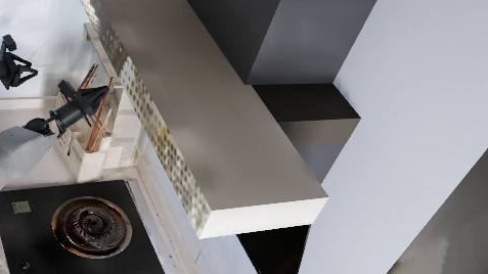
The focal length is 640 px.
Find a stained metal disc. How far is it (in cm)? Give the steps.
Pixel: (65, 213)
Endpoints: (52, 227), (131, 227)
Size in pixels = 131 - 52 = 79 px
Real size ~ 22.4 cm
Depth = focal length * real size / size in pixels = 640 * 22.4 / 79 = 181.5 cm
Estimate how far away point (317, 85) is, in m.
1.177
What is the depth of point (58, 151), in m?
1.984
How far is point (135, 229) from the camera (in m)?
1.829
